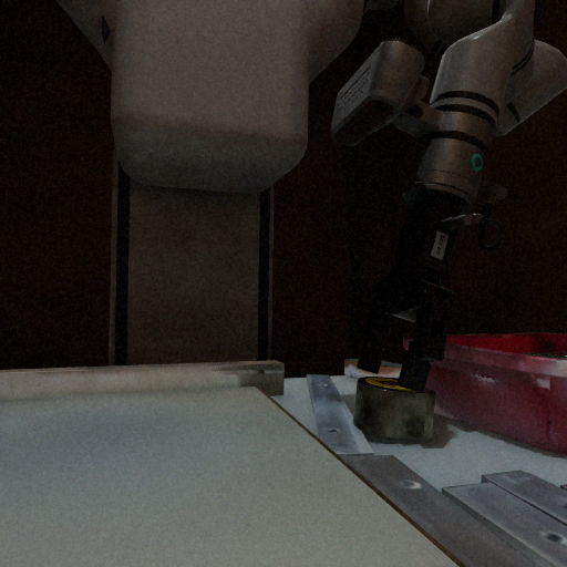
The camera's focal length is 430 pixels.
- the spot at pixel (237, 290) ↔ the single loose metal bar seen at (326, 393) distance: 9.2 inches
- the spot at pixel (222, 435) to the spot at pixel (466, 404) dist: 8.0 inches
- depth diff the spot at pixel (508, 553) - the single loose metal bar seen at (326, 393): -10.4 inches
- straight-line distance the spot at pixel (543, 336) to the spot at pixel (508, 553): 13.8 inches
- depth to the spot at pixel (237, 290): 24.3 inches
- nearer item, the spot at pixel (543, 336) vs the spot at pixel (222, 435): the spot at pixel (222, 435)
